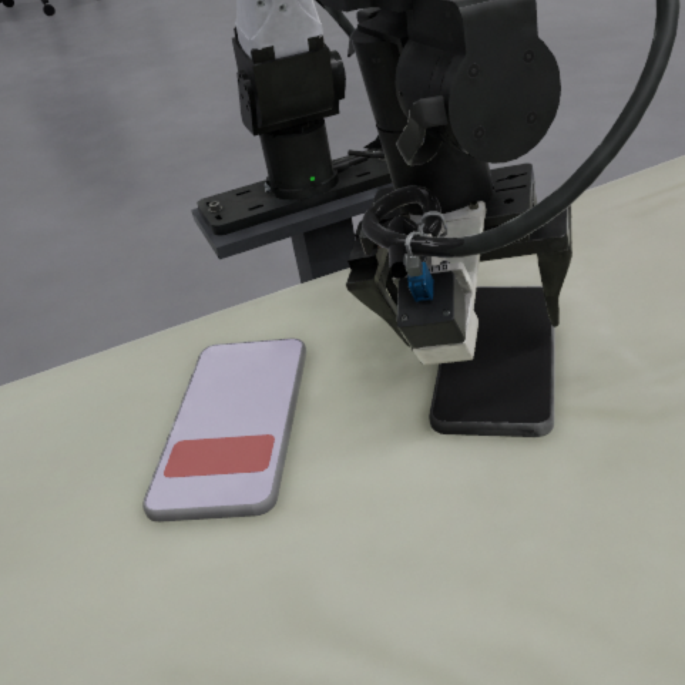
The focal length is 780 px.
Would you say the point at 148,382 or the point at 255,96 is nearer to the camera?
the point at 148,382

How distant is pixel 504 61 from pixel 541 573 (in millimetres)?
241

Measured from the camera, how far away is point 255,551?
0.418 m

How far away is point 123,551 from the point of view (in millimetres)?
434

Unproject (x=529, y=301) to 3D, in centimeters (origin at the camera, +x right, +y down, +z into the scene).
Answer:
(13.5, -3.0, 55.6)

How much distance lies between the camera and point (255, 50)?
24.68 inches

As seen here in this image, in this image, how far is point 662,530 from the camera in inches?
15.20

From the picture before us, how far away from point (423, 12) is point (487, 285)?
0.931 ft

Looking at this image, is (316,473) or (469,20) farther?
(316,473)

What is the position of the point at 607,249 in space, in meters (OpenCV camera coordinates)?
(0.215, -0.075, 0.618)

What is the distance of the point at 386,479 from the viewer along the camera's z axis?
446mm

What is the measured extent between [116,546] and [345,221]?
0.414 m

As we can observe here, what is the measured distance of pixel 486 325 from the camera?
0.539 m

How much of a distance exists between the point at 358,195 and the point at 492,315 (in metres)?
0.245

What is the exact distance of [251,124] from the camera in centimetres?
69.0

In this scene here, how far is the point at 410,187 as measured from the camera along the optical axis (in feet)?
1.396
